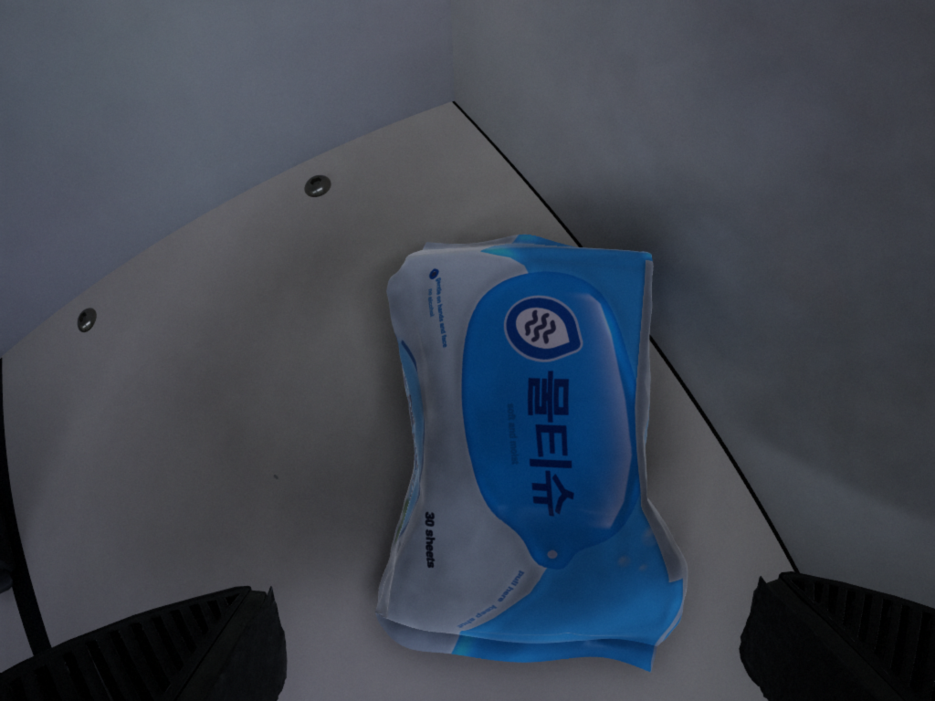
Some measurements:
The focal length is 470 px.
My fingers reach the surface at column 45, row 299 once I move twenty-three centimetres to the left, seven centimetres up and eleven centimetres forward.
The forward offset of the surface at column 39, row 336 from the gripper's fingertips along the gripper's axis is eleven centimetres.
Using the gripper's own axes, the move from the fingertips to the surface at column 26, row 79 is seventeen centimetres to the left, fifteen centimetres up and four centimetres forward.
